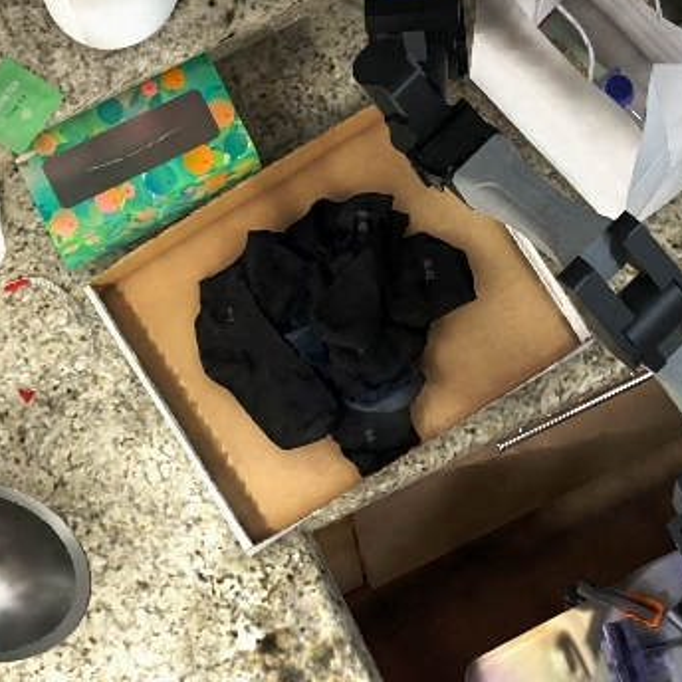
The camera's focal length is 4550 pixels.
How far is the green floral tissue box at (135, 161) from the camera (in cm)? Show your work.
Real size ≈ 21.9 cm
Edges: (39, 210), (235, 112)
Apparent size = √((235 − 39)² + (210 − 112)²) = 219 px
Depth = focal length × real size ÷ apparent size = 4550 × 21.9 ÷ 219 = 455.0 cm
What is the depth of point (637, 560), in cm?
540.5
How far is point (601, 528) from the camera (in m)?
5.416
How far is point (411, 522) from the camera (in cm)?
500.7
